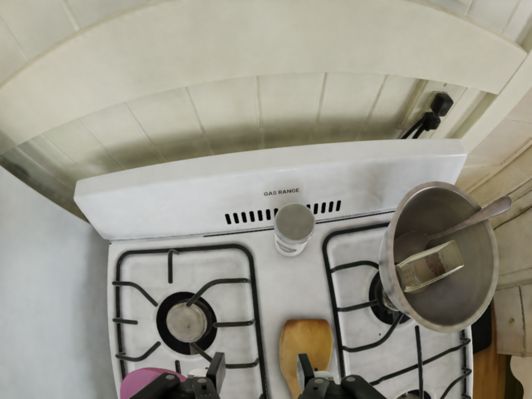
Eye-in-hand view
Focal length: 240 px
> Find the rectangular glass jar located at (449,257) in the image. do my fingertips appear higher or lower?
Lower.
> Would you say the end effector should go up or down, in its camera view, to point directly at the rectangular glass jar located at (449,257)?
Up.
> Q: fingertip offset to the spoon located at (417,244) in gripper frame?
Right 211mm, up 81mm, forward 106mm.
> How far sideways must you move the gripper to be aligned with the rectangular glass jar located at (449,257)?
Right 241mm.
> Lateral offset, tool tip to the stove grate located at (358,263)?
Right 127mm.
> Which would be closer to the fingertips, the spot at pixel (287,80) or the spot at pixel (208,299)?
The spot at pixel (208,299).
